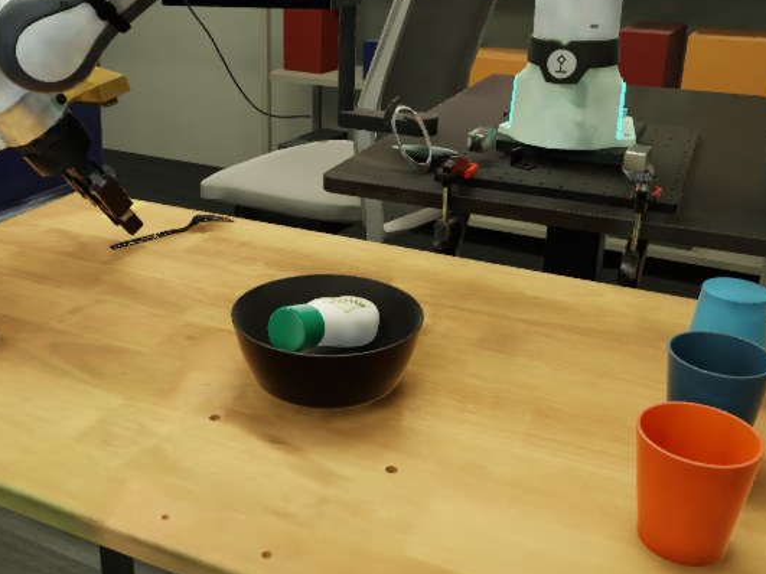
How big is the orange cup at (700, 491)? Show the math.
True size ≈ 10.5 cm
Endpoints: (700, 404), (700, 566)
Size in pixels = 566 - 404 = 162 px
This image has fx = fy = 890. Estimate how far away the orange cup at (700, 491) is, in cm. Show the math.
Depth = focal length · true size / size in pixels = 890 · 10.5 / 162 = 57.7 cm
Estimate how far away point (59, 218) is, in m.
1.216
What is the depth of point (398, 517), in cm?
62.6
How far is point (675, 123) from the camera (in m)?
1.506
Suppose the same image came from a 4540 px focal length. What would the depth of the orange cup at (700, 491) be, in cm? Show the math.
Depth = focal length · true size / size in pixels = 4540 · 10.5 / 162 = 294.3 cm
